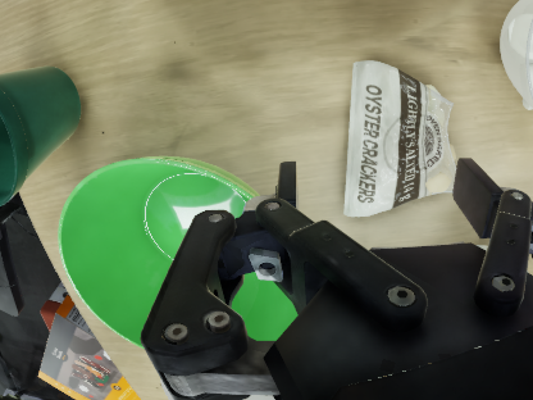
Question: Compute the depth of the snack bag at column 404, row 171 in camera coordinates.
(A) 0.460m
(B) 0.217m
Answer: B

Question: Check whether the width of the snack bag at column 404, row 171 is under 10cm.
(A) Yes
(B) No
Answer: A

